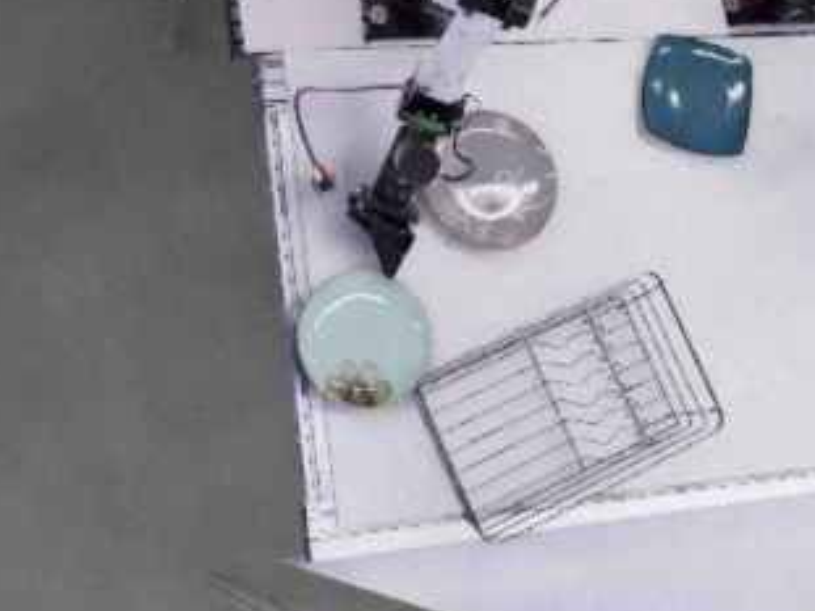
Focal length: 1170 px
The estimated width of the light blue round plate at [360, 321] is 0.7 ft.
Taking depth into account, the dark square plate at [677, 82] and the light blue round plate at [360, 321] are 2.2 ft apart.
